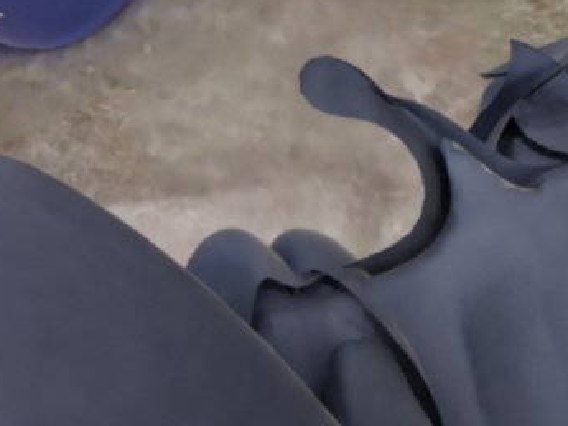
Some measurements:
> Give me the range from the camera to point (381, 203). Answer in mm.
1325 mm
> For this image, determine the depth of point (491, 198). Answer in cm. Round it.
23 cm
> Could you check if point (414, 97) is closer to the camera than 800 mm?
no
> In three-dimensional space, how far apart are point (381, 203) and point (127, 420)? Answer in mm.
1217 mm
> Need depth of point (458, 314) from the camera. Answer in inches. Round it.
8 in
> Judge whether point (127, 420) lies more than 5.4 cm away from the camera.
yes
